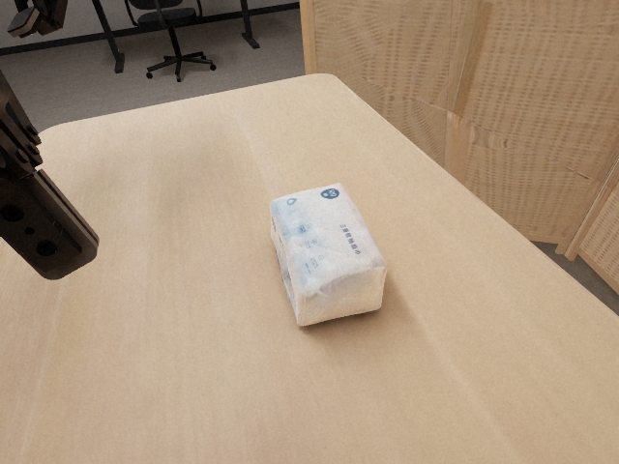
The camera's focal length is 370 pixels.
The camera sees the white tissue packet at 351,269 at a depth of 330 mm.
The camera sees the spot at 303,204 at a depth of 408 mm.
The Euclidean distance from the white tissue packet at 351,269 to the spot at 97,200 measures 458 mm.
